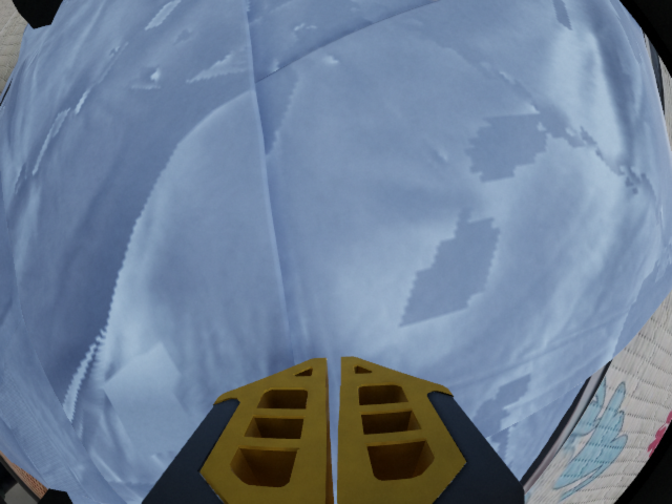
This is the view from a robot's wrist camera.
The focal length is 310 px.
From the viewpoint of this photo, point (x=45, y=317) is 10 centimeters away.
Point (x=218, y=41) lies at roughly 10 centimeters from the camera.
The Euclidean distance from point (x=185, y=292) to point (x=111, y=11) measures 17 centimeters.
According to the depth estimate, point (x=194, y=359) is 10 centimeters from the camera.
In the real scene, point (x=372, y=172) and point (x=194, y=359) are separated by 9 centimeters, point to point.
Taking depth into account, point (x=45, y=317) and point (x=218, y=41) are 15 centimeters apart.
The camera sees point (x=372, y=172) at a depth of 10 centimeters.
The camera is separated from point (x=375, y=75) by 10 centimeters.
